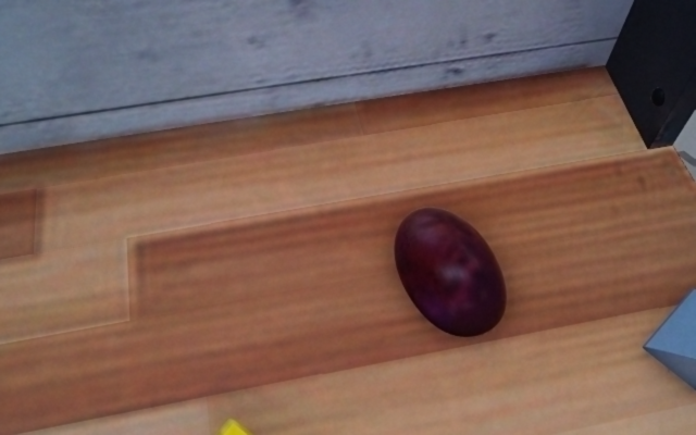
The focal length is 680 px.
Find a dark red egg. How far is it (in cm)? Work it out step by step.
Position in the image: (450, 299)
Edge pixels: (418, 208), (481, 334)
Apparent span = sqrt((481 - 418)^2 + (334 - 208)^2) = 141 px
Actual span ≈ 4.6 cm
Depth = focal length * actual span / apparent span = 680 * 4.6 / 141 = 22.2 cm
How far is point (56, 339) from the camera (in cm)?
21.4
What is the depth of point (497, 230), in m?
0.237
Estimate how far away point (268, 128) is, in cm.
26.1
